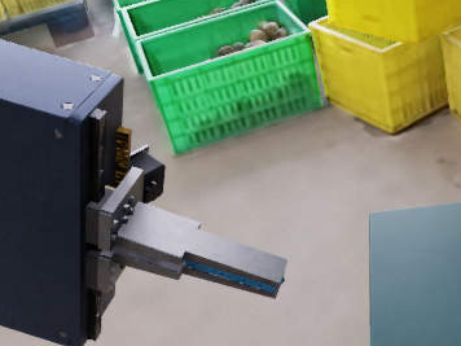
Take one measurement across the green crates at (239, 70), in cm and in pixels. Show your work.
Real size ≈ 47.2 cm
Edges: (155, 98), (312, 46)
Size in pixels = √((312 − 155)² + (98 − 46)²) = 165 px
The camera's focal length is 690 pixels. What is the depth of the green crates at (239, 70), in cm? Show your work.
Depth = focal length × real size ÷ size in pixels = 690 × 47.2 ÷ 165 = 197.4 cm
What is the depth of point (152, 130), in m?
2.202
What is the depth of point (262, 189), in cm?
179.9
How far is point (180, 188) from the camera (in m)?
1.875
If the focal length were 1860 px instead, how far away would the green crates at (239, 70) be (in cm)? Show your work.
Depth = focal length × real size ÷ size in pixels = 1860 × 47.2 ÷ 165 = 532.1 cm
